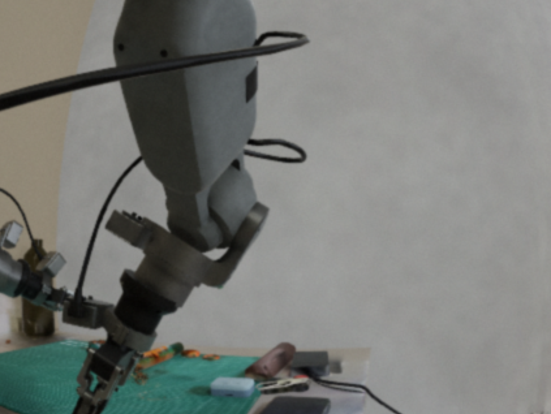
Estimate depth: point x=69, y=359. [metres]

Relative to the camera, point x=69, y=359 sits at a depth of 0.642 meters.

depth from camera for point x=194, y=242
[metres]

The depth of point x=194, y=242 is 0.361 meters.

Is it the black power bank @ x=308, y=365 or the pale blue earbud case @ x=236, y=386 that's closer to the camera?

Of the pale blue earbud case @ x=236, y=386 and the black power bank @ x=308, y=365, the one nearer the lens is the pale blue earbud case.

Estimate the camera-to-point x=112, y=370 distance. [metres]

In this image, the depth of point x=112, y=370 is roughly 0.301 meters.

